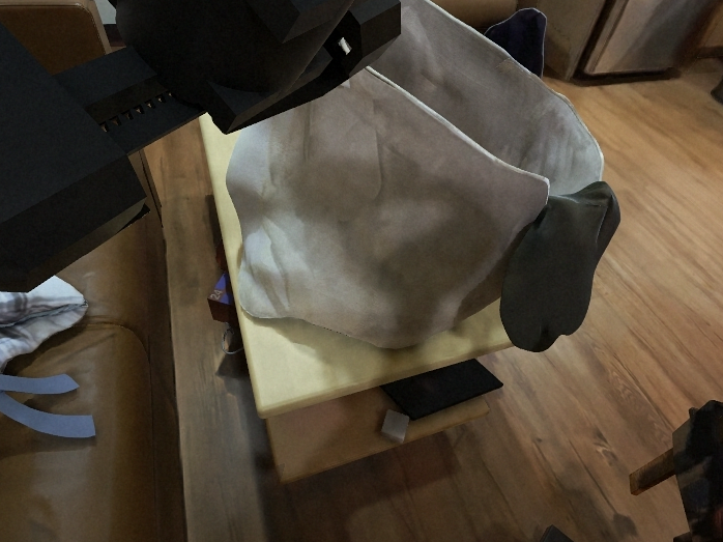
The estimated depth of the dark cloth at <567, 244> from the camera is 49.0 centimetres.
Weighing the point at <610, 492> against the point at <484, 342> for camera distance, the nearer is the point at <484, 342>.
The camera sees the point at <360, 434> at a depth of 93.7 centimetres.
